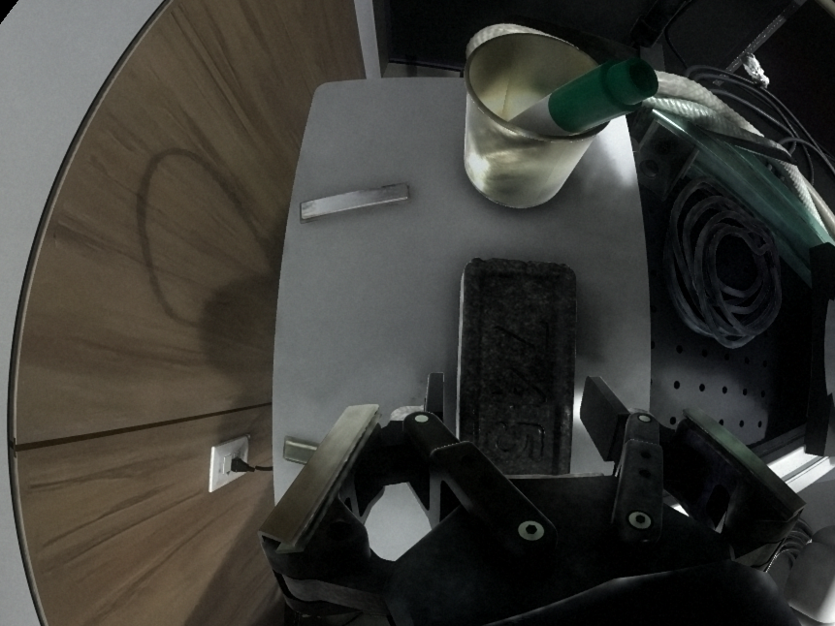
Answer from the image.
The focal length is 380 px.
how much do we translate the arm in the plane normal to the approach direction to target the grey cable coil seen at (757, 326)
200mm right, 16mm up.
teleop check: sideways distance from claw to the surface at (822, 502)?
387mm right.
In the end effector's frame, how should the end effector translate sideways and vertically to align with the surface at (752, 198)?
211mm right, 112mm up.
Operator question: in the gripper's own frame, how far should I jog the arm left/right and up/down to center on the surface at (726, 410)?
184mm right, 51mm down.
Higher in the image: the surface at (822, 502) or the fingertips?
The fingertips.
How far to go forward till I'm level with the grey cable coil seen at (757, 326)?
56mm.
